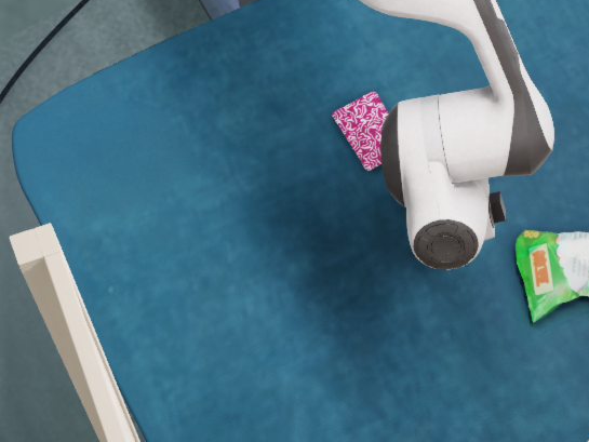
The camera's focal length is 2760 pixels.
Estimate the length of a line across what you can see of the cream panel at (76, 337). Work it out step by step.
Real span ≈ 3.8 cm
Edges: (56, 346), (94, 330)
Span in the image = √((94 − 56)² + (346 − 330)²) = 41 px
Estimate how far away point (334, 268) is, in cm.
327.4
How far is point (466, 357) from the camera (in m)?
3.230
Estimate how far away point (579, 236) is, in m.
3.236
